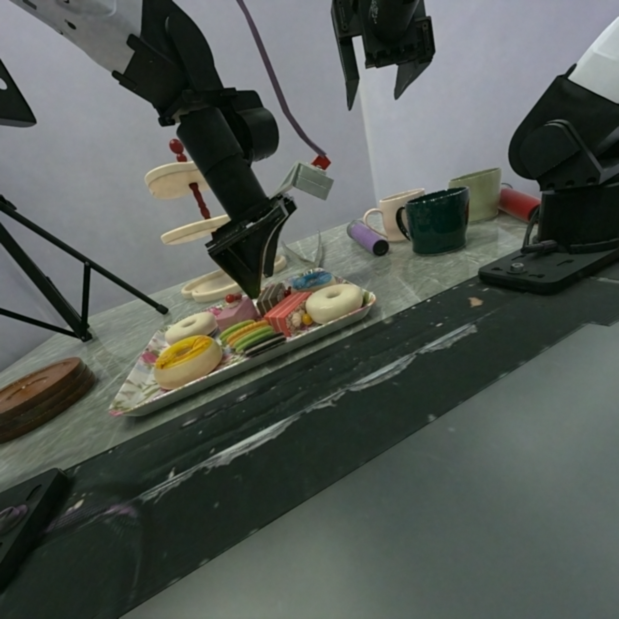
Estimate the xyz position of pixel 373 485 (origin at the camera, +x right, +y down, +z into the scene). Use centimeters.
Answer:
(3.3, 9.1, 12.3)

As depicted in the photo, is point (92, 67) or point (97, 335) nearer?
point (97, 335)

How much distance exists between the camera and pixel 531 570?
0.09 m

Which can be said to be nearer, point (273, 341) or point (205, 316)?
point (273, 341)

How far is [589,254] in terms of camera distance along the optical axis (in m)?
0.23

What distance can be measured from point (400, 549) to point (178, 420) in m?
0.19

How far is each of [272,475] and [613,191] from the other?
356mm

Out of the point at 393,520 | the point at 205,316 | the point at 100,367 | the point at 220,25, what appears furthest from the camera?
the point at 220,25

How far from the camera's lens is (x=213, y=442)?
7.01 inches

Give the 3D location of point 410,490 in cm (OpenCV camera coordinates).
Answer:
(4.9, 8.9, 11.7)

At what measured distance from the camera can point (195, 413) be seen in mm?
212

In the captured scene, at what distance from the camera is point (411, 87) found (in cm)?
68.3

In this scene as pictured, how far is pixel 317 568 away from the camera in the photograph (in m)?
0.10

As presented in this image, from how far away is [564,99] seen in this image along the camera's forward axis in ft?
0.66

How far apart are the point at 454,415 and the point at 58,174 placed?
1.04 meters

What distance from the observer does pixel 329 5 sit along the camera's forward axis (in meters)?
0.76

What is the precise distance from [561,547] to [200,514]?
0.16 meters
